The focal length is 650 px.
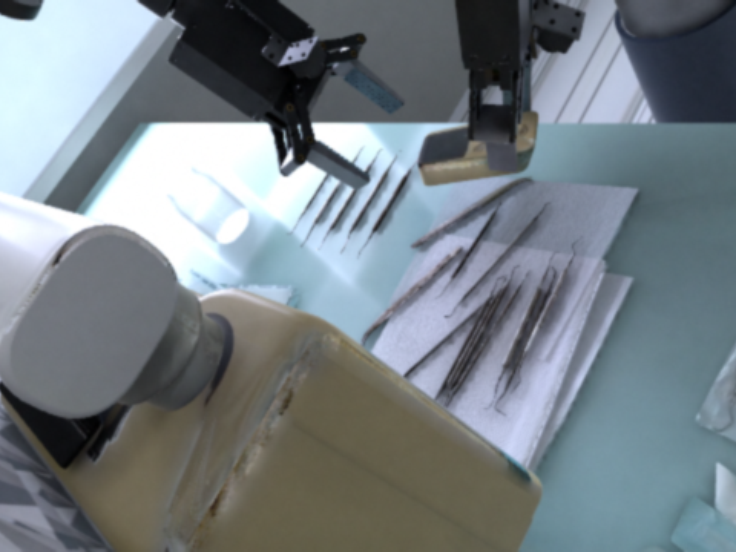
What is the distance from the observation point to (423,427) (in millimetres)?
336

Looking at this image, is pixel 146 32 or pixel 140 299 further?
pixel 146 32

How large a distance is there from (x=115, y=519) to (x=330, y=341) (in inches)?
4.81

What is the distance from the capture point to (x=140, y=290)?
0.239 m

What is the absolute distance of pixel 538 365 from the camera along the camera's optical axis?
608 millimetres

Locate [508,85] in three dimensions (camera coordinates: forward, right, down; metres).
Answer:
(0.467, 0.099, -0.135)

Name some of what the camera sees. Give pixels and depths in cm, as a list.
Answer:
- white paper towels (534, 399): 59.2 cm
- rusty steel tweezers (374, 325): 74.7 cm
- steel dental instrument (525, 321): 63.5 cm

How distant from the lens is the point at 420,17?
86.16 inches

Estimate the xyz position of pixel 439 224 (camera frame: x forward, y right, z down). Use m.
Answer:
(0.785, 0.085, -0.061)

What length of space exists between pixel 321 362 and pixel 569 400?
36.1cm

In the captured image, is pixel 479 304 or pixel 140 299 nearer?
pixel 140 299

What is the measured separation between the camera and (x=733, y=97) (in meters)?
0.860

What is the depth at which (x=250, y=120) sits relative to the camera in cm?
181.7

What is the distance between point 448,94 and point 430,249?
67.08 inches

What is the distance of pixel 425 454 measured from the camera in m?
0.341

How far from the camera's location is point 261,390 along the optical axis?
0.272 meters

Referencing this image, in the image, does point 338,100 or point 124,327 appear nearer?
point 124,327

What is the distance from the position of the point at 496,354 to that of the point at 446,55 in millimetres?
1875
